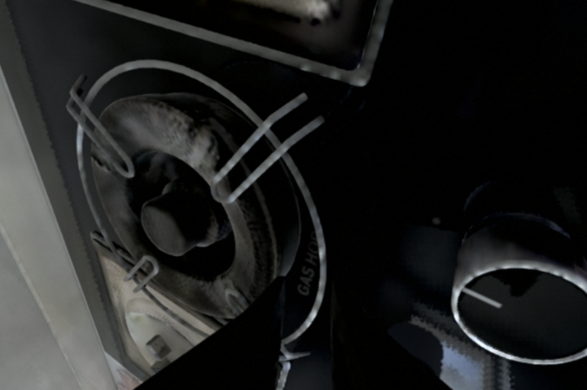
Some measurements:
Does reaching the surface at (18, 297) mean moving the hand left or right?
Measured against the claw, the surface at (18, 297) lies left.
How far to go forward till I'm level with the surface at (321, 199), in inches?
Counting only the direction the gripper points, the surface at (321, 199) is ahead of the jaw tips by 1.6 inches.
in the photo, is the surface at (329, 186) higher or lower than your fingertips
In the photo, the surface at (329, 186) appears higher than the fingertips.
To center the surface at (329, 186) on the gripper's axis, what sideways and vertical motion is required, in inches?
For the TCP to aim directly at the surface at (329, 186), the required in-plane correction is 0.3 inches right and 1.1 inches up.
